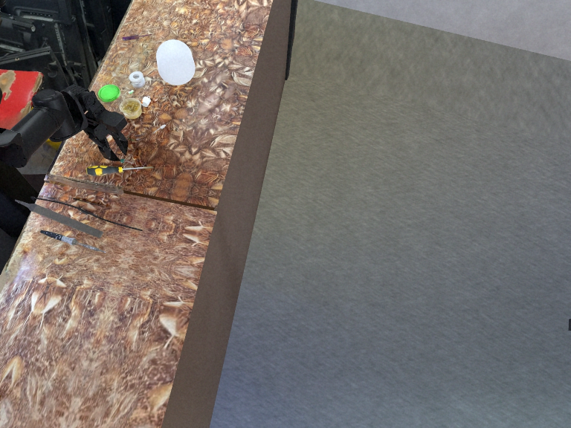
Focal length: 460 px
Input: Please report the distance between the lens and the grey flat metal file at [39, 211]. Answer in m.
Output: 1.45 metres.
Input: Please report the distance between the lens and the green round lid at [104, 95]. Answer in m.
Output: 1.64 metres.
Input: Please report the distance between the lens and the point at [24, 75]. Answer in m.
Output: 2.11 metres.
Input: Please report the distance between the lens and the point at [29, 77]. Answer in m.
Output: 2.11 metres.
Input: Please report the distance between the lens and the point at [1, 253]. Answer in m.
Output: 2.15 metres.
